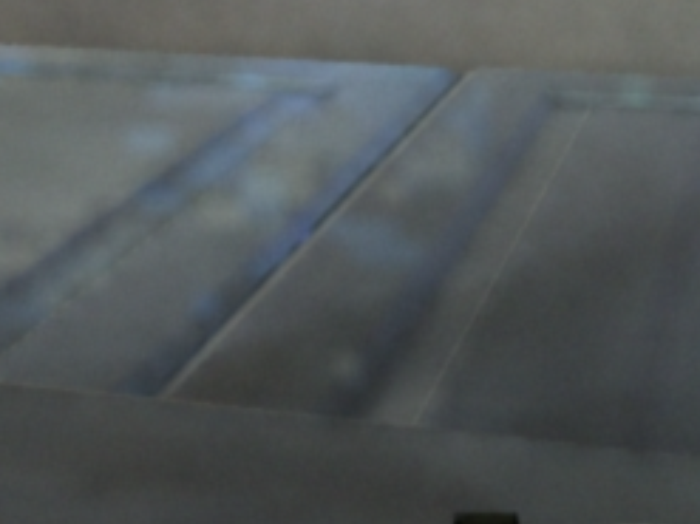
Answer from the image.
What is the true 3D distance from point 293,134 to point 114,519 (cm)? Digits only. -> 51.4
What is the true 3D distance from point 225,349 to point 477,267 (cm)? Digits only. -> 12.1
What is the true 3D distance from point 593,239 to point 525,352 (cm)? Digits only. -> 11.4
